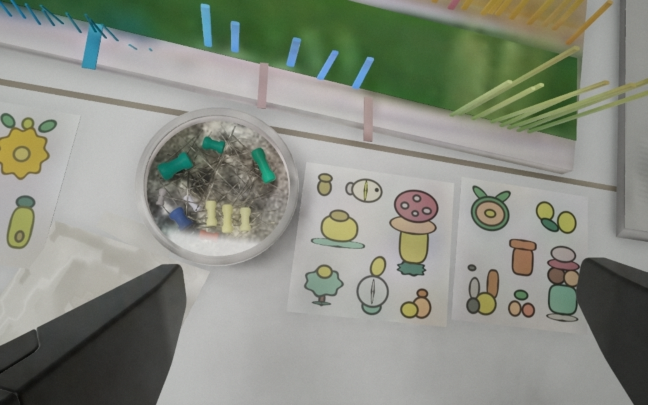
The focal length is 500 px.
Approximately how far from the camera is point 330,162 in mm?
234

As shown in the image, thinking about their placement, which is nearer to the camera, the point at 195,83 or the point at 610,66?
the point at 195,83

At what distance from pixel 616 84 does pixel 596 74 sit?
0.013 metres

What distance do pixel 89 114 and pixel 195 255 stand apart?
0.087 m

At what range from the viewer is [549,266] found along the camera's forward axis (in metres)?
0.243

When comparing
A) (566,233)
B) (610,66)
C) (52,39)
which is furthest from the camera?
(610,66)

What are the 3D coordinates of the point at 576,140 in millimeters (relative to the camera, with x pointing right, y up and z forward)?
(125, 31, 248)

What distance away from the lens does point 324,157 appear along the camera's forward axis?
0.234 m

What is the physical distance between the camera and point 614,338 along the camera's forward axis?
96 millimetres

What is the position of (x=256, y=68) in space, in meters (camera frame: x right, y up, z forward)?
(-0.030, 0.060, 0.225)

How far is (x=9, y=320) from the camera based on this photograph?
0.199 metres

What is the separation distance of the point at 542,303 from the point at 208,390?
6.23 inches

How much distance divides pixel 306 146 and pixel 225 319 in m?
0.086

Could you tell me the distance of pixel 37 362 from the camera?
65 mm

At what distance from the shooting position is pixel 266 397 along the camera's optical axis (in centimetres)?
21.4

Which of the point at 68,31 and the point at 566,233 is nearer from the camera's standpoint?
the point at 68,31

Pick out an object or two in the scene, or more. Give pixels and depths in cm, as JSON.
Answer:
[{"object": "cartoon sticker sheet", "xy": [348, 234], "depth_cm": 22.8}]

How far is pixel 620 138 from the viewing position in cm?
25.8
